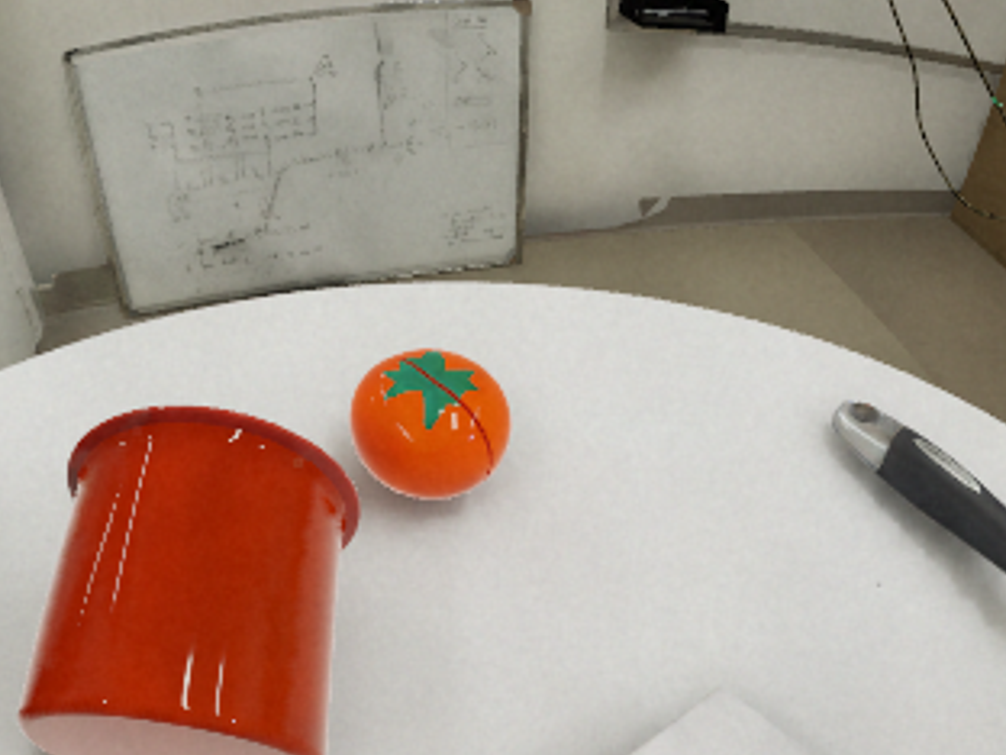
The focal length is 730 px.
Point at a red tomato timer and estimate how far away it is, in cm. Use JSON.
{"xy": [424, 450], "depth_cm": 24.1}
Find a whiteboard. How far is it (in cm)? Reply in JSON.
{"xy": [291, 211], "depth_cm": 146.5}
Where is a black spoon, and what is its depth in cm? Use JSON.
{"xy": [891, 453], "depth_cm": 25.8}
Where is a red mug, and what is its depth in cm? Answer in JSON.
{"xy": [214, 569], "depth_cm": 16.0}
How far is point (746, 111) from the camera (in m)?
1.550
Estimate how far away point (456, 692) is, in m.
0.218
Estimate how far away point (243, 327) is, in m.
0.347
